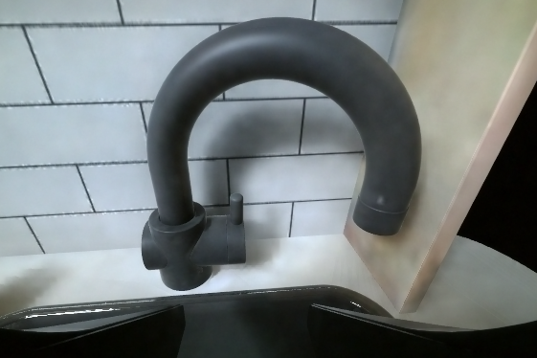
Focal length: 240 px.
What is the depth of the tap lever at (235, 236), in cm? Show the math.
Actual span ≈ 4.5 cm
Edge pixels: (233, 193), (237, 264)
Span in the image = √((237 - 233)² + (264 - 193)²) = 71 px
Distance = focal length · actual span / span in the image = 240 · 4.5 / 71 = 15.2 cm
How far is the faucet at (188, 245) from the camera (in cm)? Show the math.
Actual span ≈ 5.0 cm
Edge pixels: (141, 248), (226, 244)
Span in the image = √((226 - 141)² + (248 - 244)²) = 85 px
Distance = focal length · actual span / span in the image = 240 · 5.0 / 85 = 14.1 cm
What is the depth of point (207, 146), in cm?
15.6
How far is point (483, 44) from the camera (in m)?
0.087
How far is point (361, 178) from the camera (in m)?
0.170
